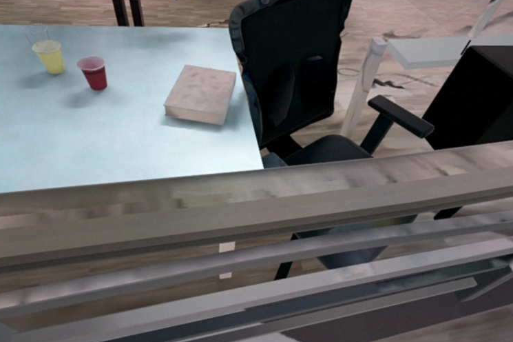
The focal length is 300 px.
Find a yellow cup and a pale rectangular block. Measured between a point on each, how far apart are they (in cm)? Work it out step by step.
Yellow cup: pixel (43, 49), depth ≈ 92.2 cm
Pale rectangular block: pixel (203, 101), depth ≈ 86.2 cm
Gap across the image ≈ 52.9 cm
Depth gap = 92.2 - 86.2 = 6.0 cm
Distance = √(gap across the image² + depth gap²) = √(52.9² + 6.0²) = 53.2 cm
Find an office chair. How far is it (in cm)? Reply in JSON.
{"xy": [300, 89], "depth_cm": 114.1}
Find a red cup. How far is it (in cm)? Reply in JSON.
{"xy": [95, 63], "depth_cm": 89.7}
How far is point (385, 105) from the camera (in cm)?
115.2
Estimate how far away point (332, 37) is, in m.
1.141
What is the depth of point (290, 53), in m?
1.040
